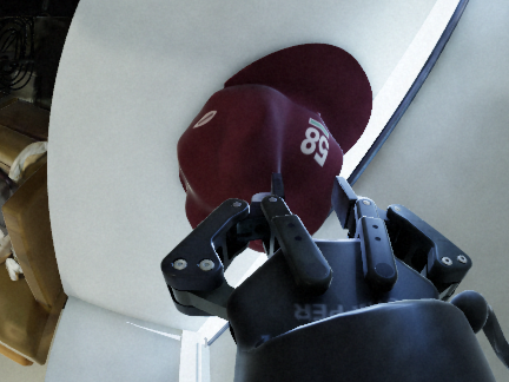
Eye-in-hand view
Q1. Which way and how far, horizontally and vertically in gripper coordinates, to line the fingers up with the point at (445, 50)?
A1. 18.1 cm to the right and 14.2 cm up.

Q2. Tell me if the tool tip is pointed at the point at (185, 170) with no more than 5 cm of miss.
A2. No.

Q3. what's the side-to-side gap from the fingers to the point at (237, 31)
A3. 6.2 cm to the left.

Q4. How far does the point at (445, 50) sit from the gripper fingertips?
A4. 24.8 cm.

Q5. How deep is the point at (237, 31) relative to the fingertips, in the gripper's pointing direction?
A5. 10.7 cm.

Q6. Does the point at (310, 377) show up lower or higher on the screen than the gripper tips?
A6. Lower.

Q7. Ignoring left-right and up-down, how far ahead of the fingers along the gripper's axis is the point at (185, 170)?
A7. 5.6 cm.

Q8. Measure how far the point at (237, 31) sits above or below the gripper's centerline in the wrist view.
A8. 13.0 cm up.

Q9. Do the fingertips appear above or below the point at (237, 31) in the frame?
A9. Below.

